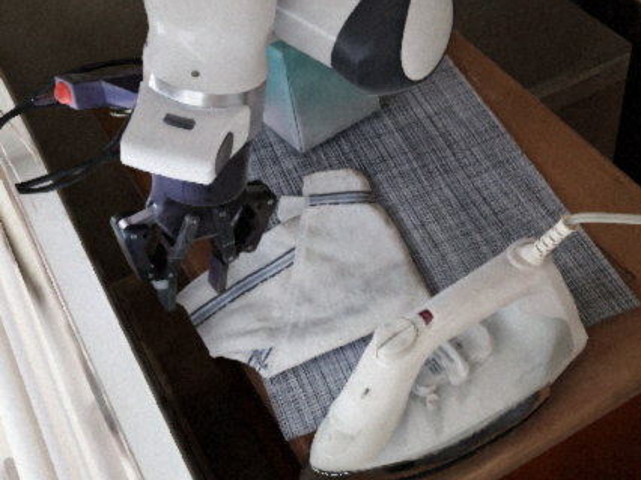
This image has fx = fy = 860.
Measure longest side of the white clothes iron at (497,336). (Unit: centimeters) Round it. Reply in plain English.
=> It comes to about 24cm.
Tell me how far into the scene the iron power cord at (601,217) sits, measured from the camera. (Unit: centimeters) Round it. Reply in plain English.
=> I'd say 60cm.
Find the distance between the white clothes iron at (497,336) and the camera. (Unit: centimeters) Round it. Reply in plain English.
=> Around 67cm.
